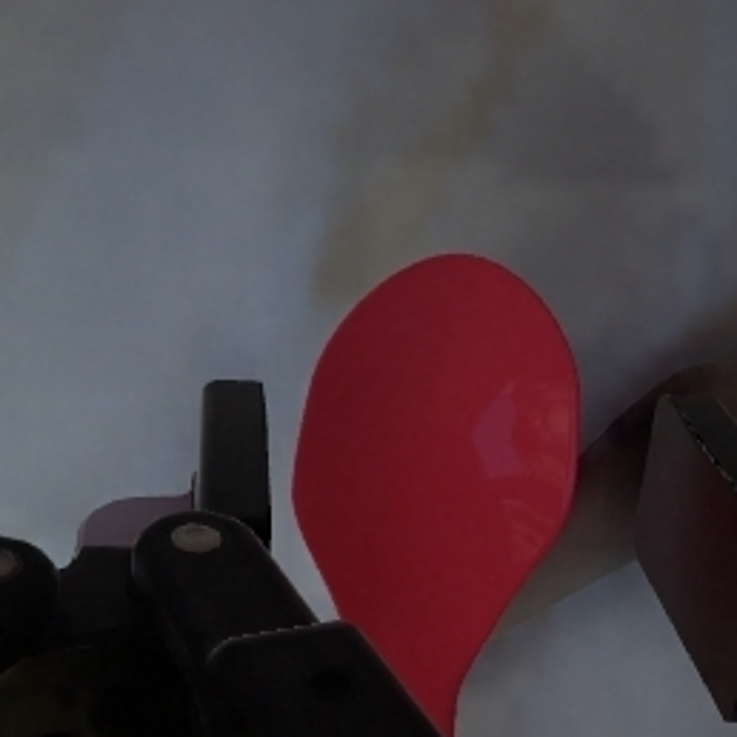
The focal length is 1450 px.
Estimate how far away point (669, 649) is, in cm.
20.2
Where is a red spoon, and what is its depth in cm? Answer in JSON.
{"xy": [429, 544], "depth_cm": 18.8}
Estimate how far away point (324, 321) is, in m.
0.182
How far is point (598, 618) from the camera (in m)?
0.200
